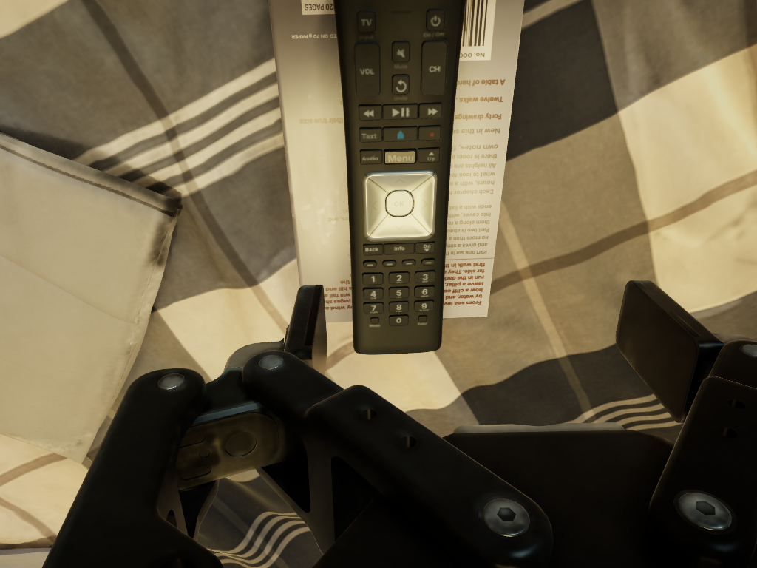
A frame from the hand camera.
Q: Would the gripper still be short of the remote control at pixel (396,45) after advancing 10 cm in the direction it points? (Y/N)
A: N
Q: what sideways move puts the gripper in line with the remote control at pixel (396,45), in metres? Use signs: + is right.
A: -0.017
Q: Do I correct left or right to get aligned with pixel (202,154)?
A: left
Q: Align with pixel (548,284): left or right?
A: right
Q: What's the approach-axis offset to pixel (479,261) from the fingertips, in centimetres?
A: 12.3
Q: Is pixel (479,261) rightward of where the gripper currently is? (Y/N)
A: Y
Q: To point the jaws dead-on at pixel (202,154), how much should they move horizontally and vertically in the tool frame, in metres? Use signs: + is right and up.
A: (-0.112, 0.015)
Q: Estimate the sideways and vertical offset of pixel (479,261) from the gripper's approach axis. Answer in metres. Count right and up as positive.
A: (0.031, -0.041)
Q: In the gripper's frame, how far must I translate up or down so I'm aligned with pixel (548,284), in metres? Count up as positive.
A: -0.073
